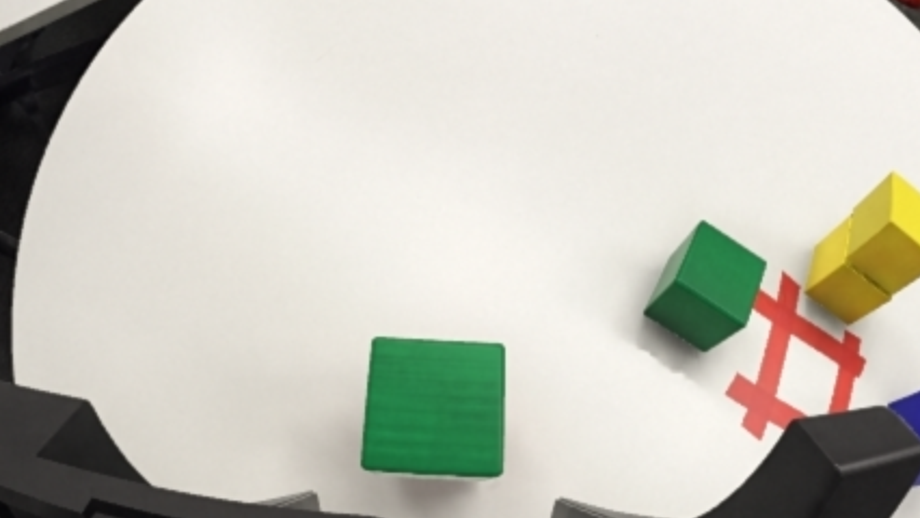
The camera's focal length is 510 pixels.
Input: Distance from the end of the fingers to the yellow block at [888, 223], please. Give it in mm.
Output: 292
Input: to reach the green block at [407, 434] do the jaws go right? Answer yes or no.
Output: no
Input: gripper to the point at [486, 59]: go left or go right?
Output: right
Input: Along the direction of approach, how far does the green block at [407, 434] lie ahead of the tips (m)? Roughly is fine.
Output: 0.03
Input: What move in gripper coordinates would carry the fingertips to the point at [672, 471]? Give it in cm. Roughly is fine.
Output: right by 13, then down by 8, then forward by 8
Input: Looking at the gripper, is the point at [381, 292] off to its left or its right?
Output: left
